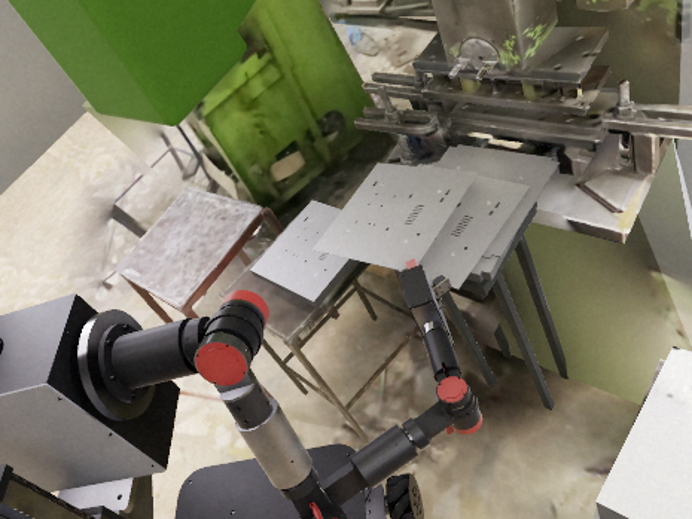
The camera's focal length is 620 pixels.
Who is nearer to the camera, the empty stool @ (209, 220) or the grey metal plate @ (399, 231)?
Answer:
Of the empty stool @ (209, 220) and the grey metal plate @ (399, 231), the lower depth value goes to the grey metal plate.
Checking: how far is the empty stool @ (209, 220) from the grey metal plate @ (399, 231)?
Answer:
The segment joining the empty stool @ (209, 220) and the grey metal plate @ (399, 231) has a length of 888 mm.
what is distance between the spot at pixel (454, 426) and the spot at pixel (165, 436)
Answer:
The spot at pixel (454, 426) and the spot at pixel (165, 436) sit about 481 mm from each other.
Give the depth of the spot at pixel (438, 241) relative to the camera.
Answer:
From the lens, the spot at pixel (438, 241) is about 1309 mm away.
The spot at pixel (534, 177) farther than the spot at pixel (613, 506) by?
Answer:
The front-to-back separation from the spot at pixel (613, 506) back to the spot at pixel (534, 177) is 417 mm.
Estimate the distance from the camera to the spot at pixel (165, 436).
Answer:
Looking through the camera, the spot at pixel (165, 436) is about 1039 mm away.
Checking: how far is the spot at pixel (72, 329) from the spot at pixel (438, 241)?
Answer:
The actual distance between the spot at pixel (72, 329) and the spot at pixel (438, 241) is close to 740 mm.
